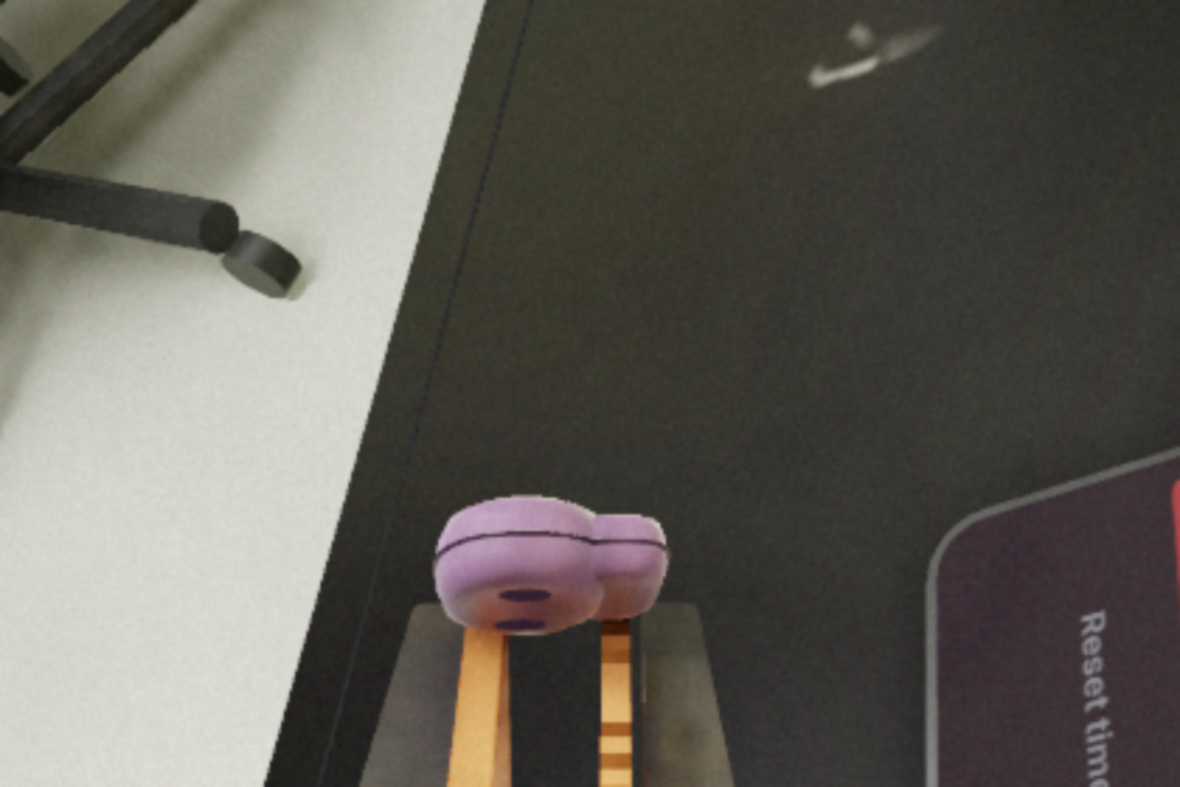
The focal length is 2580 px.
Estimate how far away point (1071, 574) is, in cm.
34.1
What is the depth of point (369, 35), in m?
2.078
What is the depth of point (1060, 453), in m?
0.367
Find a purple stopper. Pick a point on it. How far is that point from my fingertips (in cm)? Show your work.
Where the fingertips would meet: pixel (556, 700), depth ≈ 19.3 cm
Purple stopper: pixel (479, 577), depth ≈ 17.3 cm
Ahead = object depth - fingertip depth = 17.3 - 19.3 = -2.0 cm
Right of the fingertips ≈ -0.5 cm
Down from the fingertips ≈ -1.2 cm
Distance = √(ahead² + right² + down²) = √((-2.0)² + (-0.5)² + (-1.2)²) = 2.4 cm
